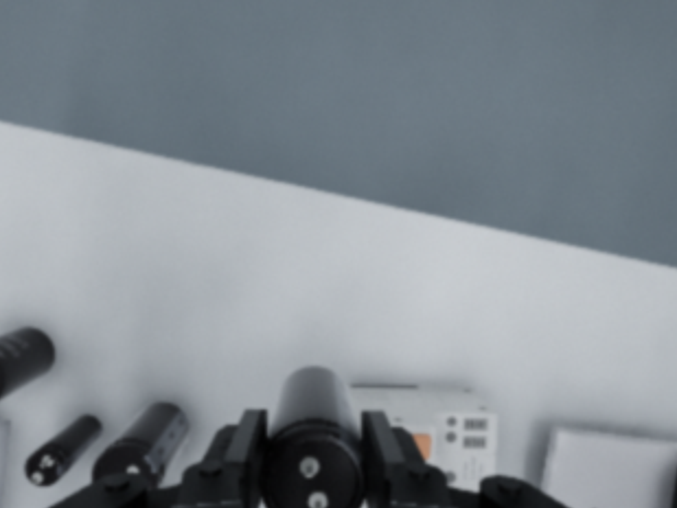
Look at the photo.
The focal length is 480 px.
Input: Depth reading at the black cylinder at (310, 410)? Use cm. Reply in plain English.
Output: About 14.3cm from the camera.
Input: need distance the black cylinder at (310, 410) to the small capacitor at (42, 467)
Use cm. Reply in plain English.
Output: 15.1cm or so.
Input: depth of point (441, 60)
Use cm. Reply in plain English.
Output: The camera is 96.6cm from point (441, 60).
